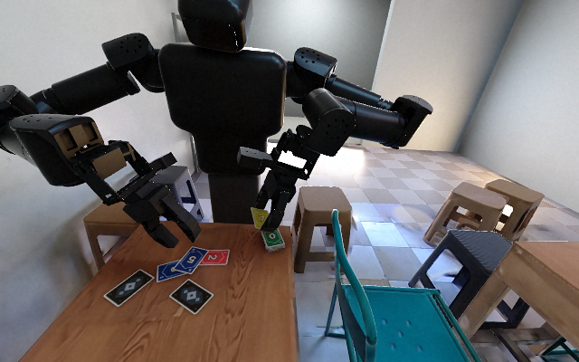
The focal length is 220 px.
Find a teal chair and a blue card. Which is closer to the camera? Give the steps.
Teal chair: pixel (411, 319), depth ≈ 76.0 cm
Blue card: pixel (195, 253), depth ≈ 60.3 cm
Compare the depths: 60.3 < 76.0
Answer: blue card
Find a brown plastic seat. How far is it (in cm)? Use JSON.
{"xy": [482, 204], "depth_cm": 144.4}
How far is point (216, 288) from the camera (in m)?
0.521
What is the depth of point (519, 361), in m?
0.904
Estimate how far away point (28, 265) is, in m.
0.853
